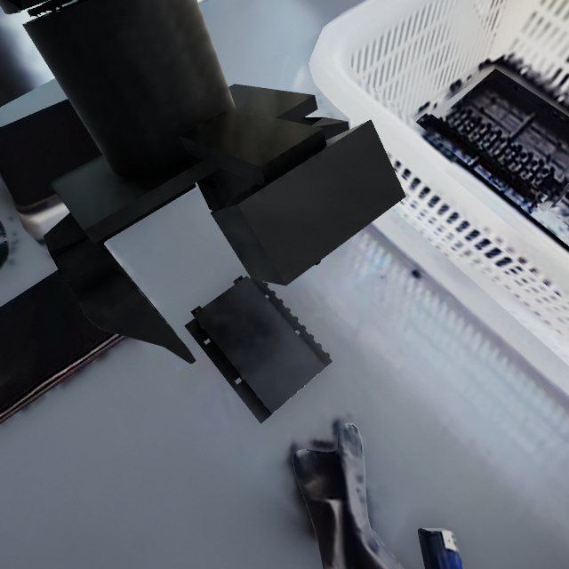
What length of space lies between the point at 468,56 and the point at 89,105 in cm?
38.2

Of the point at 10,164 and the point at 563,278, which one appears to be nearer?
the point at 563,278

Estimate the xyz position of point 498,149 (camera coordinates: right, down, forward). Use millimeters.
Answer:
(195, -123, 373)

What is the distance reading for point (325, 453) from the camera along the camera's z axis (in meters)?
0.269

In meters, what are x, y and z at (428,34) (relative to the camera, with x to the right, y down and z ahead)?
(0.116, -0.201, 0.327)

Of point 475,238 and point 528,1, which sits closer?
point 475,238

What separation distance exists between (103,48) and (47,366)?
22.5cm

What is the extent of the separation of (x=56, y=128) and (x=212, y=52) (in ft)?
0.675

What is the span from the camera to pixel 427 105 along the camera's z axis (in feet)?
1.283

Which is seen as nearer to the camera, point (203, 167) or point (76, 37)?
point (76, 37)

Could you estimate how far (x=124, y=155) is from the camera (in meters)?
0.148

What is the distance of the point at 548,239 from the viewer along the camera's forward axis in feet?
0.718

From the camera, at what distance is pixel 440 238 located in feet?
1.075

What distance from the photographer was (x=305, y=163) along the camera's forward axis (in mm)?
96

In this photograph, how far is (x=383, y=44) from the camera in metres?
0.299

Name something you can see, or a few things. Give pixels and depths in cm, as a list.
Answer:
- black rectangular module (488, 111): 39.1 cm
- black rectangular block (262, 328): 29.7 cm

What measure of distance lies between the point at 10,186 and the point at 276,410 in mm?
234

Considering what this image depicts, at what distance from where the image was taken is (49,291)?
0.296 metres
